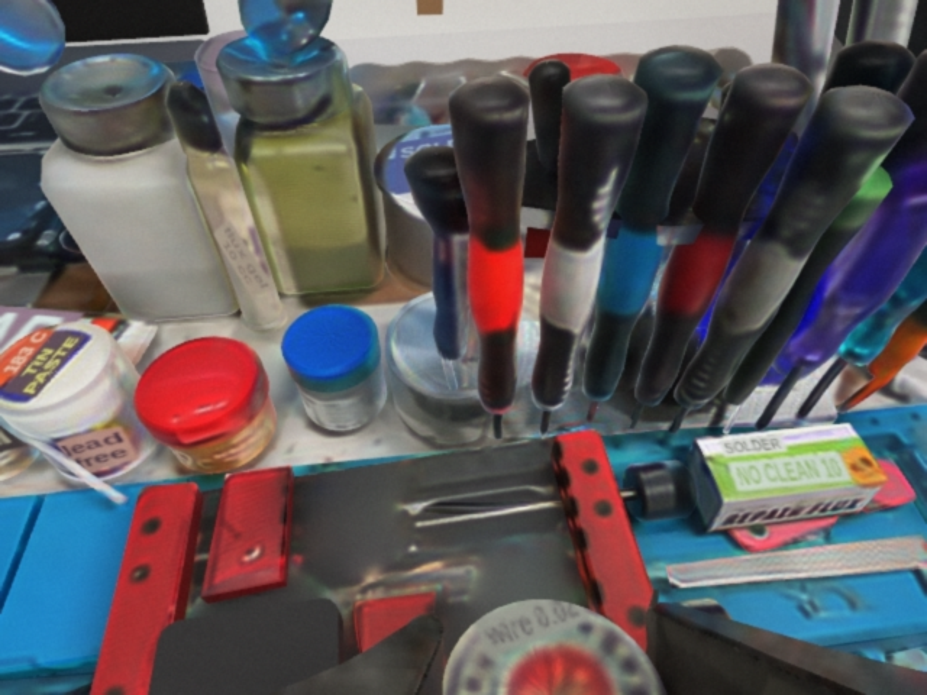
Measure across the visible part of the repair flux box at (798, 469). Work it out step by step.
Real size: about 3.3 cm
Edges: (794, 428), (805, 541)
Apparent size = sqrt((805 - 794)^2 + (541 - 428)^2) = 114 px
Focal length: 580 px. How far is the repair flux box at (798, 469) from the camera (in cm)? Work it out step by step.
Depth = focal length * real size / apparent size = 580 * 3.3 / 114 = 16.8 cm
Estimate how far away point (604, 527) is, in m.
0.149
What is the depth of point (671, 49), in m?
0.111
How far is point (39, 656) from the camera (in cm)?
14.8
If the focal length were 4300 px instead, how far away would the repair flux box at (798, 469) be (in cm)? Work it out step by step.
Depth = focal length * real size / apparent size = 4300 * 3.3 / 114 = 124.5 cm
